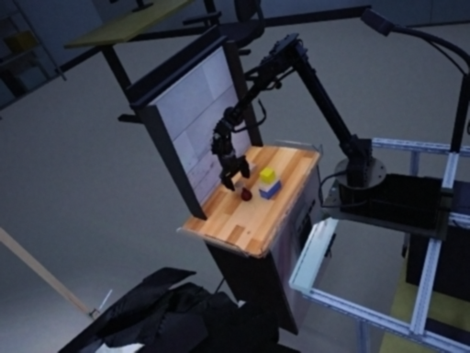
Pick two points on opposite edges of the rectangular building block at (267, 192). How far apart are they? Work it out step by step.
True span ≈ 6.3 cm
Endpoints: (260, 196), (280, 187)
Span in the image = √((280 − 260)² + (196 − 187)²) = 22 px
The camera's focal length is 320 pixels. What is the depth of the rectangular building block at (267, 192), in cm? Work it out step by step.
Depth = focal length × true span ÷ span in the image = 320 × 6.3 ÷ 22 = 91.6 cm
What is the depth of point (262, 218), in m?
0.84
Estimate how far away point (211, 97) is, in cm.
89.6
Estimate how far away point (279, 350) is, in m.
0.63
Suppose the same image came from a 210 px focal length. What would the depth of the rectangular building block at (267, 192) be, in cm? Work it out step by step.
Depth = focal length × true span ÷ span in the image = 210 × 6.3 ÷ 22 = 60.1 cm
